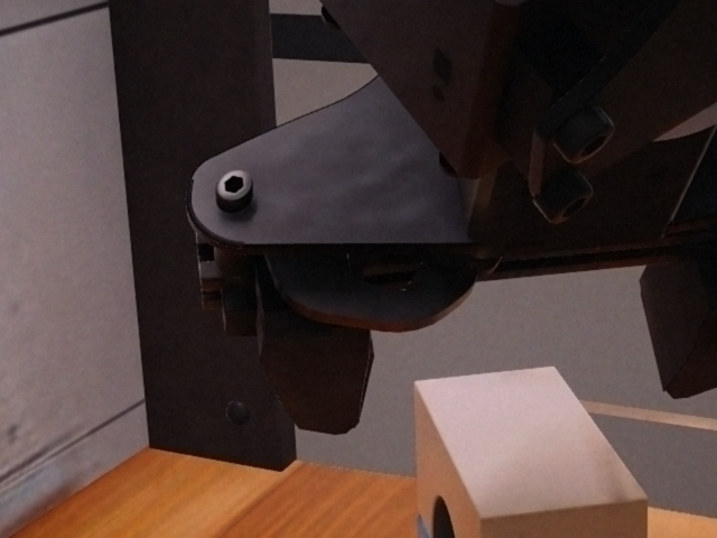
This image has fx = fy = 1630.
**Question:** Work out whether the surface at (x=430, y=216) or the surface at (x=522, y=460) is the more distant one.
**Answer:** surface at (x=522, y=460)

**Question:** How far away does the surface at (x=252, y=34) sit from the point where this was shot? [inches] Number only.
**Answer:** 15.4

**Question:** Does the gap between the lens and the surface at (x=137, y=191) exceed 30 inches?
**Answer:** no

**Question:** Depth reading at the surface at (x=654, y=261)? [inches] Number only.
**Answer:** 9.8

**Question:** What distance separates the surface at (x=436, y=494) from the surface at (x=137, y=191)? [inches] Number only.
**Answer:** 5.6

